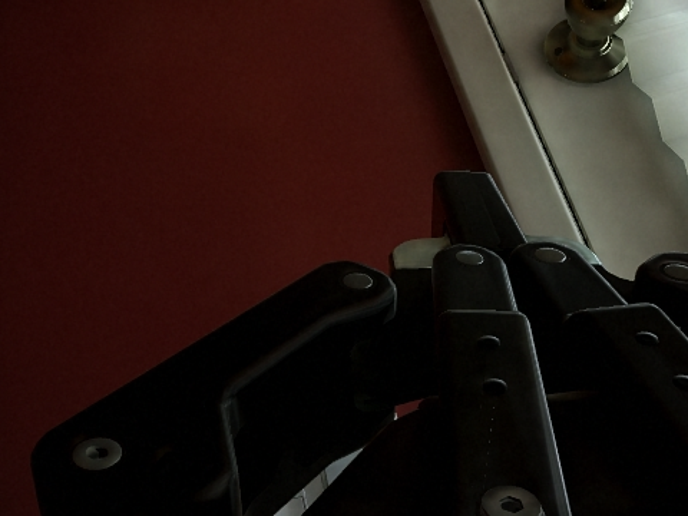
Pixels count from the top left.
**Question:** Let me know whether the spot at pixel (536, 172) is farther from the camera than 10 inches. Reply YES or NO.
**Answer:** YES

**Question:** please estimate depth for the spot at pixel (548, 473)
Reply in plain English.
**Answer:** 3.1 inches or so.

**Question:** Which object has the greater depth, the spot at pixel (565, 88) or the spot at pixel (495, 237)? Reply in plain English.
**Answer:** The spot at pixel (565, 88) is the more distant one.

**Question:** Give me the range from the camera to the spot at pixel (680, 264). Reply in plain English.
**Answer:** Close to 4.9 inches.

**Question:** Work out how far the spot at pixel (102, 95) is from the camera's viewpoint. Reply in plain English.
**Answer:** Roughly 26.7 inches from the viewpoint.

